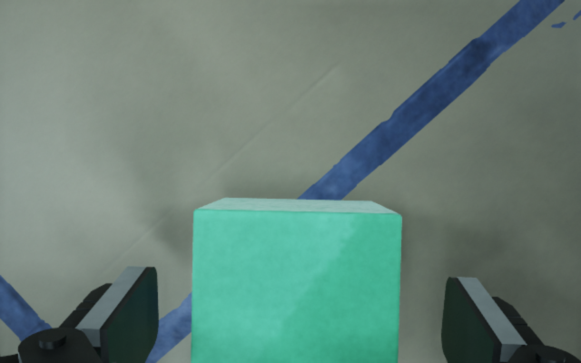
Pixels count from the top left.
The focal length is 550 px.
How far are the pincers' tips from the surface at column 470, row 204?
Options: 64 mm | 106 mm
64 mm
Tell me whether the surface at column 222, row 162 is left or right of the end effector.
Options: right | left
left
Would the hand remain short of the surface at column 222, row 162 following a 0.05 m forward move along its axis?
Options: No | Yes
No
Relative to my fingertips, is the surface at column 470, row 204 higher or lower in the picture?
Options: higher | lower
higher
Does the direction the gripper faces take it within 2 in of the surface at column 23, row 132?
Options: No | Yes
No
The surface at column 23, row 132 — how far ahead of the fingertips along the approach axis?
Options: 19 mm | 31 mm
31 mm
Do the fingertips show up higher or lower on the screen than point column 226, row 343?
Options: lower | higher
higher
